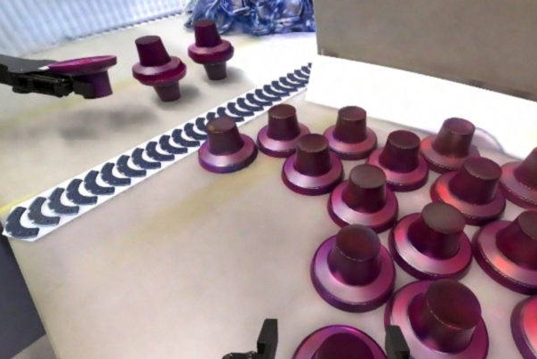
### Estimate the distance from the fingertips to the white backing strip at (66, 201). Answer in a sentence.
The distance separating the white backing strip at (66, 201) from the fingertips is 344 millimeters.

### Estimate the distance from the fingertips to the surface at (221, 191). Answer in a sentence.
The distance separating the surface at (221, 191) from the fingertips is 232 millimeters.

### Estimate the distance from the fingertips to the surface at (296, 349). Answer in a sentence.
The distance separating the surface at (296, 349) from the fingertips is 69 millimeters.

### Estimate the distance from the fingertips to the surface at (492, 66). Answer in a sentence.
The distance separating the surface at (492, 66) from the fingertips is 353 millimeters.

